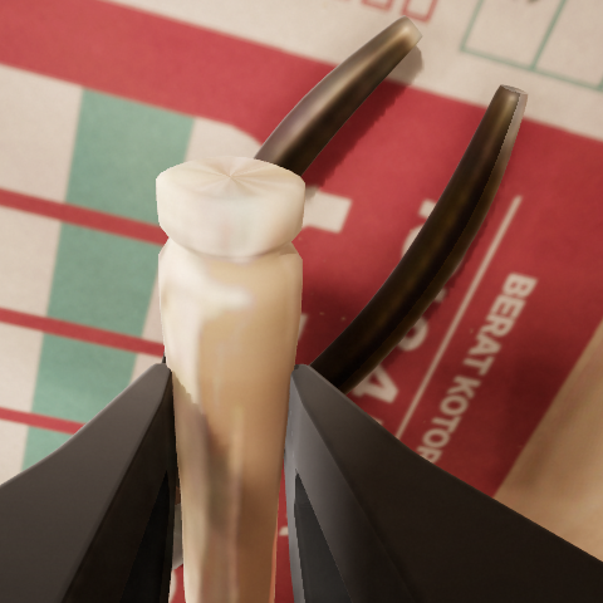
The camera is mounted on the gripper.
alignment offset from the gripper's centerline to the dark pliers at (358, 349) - 2.7 centimeters right / 2.1 centimeters down
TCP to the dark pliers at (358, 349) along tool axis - 4.5 centimeters
